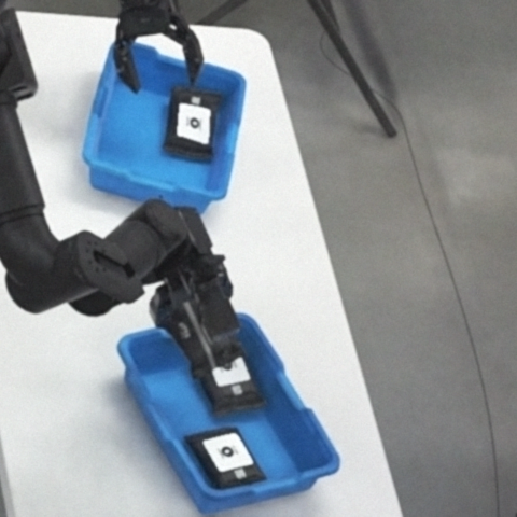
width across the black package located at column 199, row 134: 0.08 m
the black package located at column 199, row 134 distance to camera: 4.42 m
